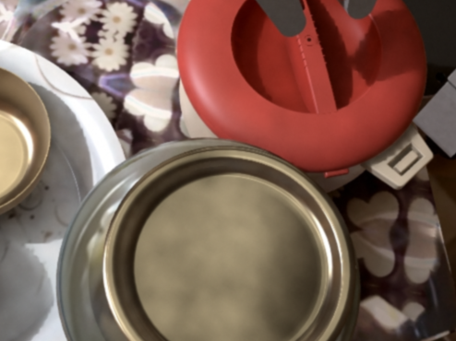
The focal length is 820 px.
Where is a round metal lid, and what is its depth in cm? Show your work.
Pixel: (209, 229)
Edges: (102, 269), (356, 269)
Apparent size = 356 - 102 = 254 px
Real size ~ 15.0 cm
Depth = focal length * real size / apparent size = 820 * 15.0 / 254 = 48.4 cm
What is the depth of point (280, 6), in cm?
52.2
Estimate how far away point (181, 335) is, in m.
0.469
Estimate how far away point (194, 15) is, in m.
0.604
